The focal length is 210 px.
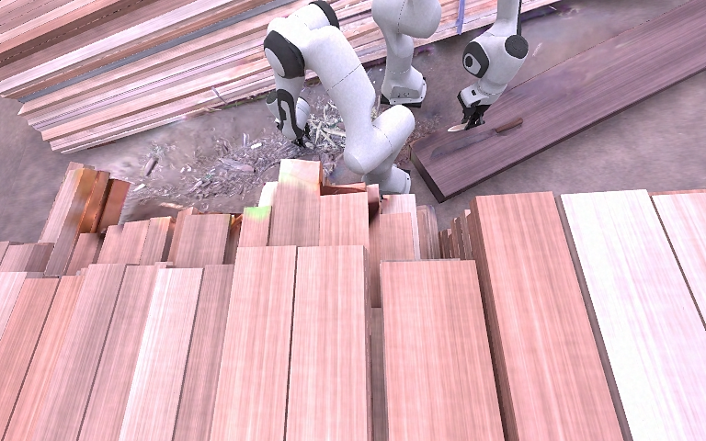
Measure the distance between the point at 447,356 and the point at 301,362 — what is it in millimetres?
238

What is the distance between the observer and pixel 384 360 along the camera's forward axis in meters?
0.39

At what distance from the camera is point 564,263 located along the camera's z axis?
337 millimetres

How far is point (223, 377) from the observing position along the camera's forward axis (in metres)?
0.36

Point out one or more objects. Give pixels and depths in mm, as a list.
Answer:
- dark wooden board (642, 51): 907 mm
- long sawn beam (265, 353): 363 mm

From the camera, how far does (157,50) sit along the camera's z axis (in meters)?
1.15

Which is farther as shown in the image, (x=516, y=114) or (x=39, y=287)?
(x=516, y=114)

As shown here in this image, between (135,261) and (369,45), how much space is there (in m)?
1.33

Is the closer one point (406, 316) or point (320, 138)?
point (406, 316)

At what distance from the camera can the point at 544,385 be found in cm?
30.0

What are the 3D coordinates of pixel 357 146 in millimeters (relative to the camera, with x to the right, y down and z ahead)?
(12, -207, 598)

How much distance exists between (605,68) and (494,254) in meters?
1.22

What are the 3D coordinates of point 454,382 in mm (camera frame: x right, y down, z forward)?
(159, 254, 334)

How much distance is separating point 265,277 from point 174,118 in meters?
1.47

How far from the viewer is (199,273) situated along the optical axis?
51.2 cm

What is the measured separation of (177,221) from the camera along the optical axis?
0.69 m

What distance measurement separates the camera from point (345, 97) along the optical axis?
54.3cm
